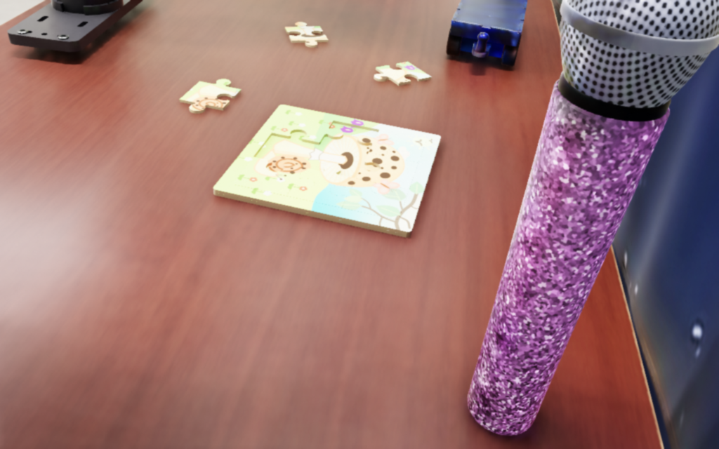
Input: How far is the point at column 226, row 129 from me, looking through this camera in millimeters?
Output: 544 mm
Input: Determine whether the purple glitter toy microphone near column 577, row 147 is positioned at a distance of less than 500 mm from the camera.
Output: yep
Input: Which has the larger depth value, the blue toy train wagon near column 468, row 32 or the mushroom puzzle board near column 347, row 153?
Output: the blue toy train wagon
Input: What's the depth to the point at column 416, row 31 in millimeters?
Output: 769 mm
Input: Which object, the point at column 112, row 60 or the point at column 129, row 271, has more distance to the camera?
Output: the point at column 112, row 60
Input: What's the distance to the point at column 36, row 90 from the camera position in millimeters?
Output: 569 mm
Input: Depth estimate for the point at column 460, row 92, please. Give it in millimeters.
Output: 643 mm
